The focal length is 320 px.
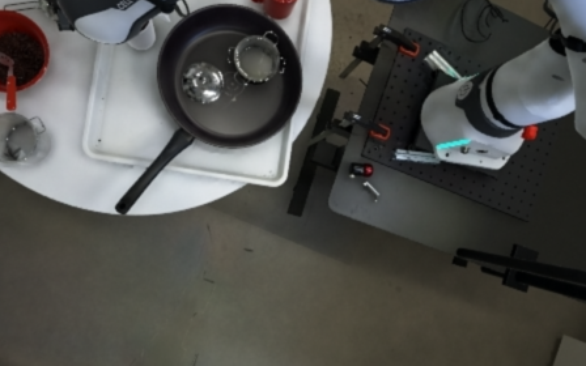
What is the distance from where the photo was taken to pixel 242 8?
2.319 ft

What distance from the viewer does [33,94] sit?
65.6 cm

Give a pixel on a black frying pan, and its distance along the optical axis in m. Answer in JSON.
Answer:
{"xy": [240, 113], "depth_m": 0.743}

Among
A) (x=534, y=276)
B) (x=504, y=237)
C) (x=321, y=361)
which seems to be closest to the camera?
(x=534, y=276)

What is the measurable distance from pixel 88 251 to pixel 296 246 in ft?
3.031

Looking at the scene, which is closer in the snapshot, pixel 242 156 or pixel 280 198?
pixel 242 156

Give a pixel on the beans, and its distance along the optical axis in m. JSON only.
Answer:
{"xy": [35, 64], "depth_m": 0.641}

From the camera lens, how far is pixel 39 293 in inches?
49.22

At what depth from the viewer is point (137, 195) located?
0.613m

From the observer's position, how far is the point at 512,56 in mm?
816

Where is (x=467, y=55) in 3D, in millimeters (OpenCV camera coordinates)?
(386, -285, 776)

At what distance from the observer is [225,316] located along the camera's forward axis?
1.412 metres

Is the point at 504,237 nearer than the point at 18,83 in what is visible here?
No

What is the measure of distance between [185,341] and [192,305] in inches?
6.53

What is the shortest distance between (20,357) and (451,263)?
1.979 m

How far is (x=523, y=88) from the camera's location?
1.653ft

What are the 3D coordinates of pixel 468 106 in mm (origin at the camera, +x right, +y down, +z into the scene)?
(302, -132, 597)

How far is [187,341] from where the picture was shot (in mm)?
1368

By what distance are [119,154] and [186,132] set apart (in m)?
0.159
